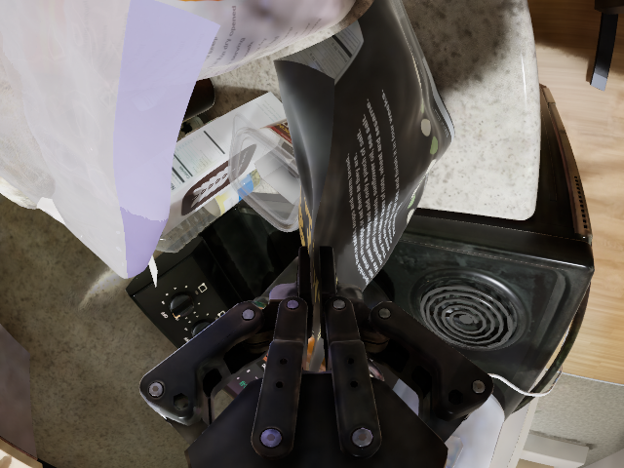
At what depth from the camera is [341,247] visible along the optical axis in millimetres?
207

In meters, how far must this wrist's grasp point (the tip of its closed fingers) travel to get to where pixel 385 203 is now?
0.077

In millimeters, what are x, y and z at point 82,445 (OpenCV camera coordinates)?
(-549, 505, 409)

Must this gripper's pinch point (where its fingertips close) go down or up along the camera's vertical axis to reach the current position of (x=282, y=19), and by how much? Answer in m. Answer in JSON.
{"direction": "up", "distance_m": 0.185}

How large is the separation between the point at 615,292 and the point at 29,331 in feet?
6.948

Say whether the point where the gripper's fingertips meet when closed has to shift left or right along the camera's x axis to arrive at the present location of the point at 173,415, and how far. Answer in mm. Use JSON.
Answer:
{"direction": "left", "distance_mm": 47}

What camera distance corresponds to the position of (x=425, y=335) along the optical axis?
0.102 m

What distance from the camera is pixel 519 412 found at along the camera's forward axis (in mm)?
1199

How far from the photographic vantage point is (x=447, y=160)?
0.306 m

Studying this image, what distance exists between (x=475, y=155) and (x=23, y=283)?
2.389 feet

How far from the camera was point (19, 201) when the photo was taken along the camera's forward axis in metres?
0.149

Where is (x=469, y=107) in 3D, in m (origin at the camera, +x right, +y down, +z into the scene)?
(0.162, -0.130, 0.250)

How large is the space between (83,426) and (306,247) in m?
0.734

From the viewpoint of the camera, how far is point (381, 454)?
2.64 inches

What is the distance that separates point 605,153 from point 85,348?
1667 mm

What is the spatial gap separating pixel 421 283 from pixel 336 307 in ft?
1.035

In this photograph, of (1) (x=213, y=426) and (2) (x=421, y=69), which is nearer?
(1) (x=213, y=426)

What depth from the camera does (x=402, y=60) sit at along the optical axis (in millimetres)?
152

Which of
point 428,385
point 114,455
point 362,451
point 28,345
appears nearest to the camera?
point 362,451

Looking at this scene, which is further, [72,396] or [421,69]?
[72,396]

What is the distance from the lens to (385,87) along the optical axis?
14.6 cm

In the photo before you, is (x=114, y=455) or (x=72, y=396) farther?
(x=114, y=455)

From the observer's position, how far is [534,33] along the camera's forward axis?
612 millimetres

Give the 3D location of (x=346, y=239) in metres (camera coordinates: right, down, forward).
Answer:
(0.025, 0.004, 0.206)

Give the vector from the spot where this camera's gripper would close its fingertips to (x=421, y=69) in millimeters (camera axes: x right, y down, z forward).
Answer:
(91, -153, 46)

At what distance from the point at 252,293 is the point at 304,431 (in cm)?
59.0

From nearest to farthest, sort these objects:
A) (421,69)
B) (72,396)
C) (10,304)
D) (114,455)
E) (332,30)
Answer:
(421,69) < (332,30) < (10,304) < (72,396) < (114,455)
